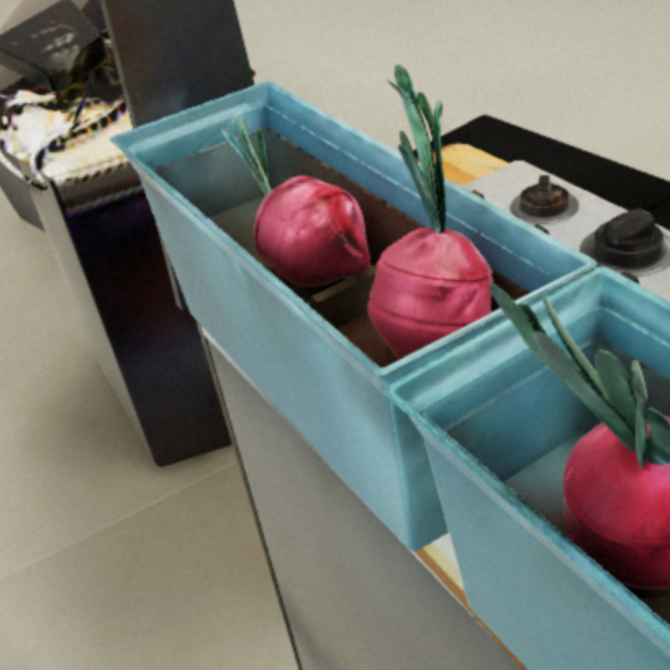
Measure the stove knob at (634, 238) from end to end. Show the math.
Actual size ≈ 4.6 cm
Opposite edges: (593, 252), (661, 229)
Size in pixels = √((661 - 593)² + (252 - 229)²) = 72 px
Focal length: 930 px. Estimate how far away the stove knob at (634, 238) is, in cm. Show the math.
Distance = focal length × actual size / size in pixels = 930 × 4.6 / 72 = 59.4 cm
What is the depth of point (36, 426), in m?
1.467
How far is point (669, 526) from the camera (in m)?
0.263
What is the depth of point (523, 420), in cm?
34.2
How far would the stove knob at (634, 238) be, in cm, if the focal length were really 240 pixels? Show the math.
Distance = focal length × actual size / size in pixels = 240 × 4.6 / 72 = 15.3 cm
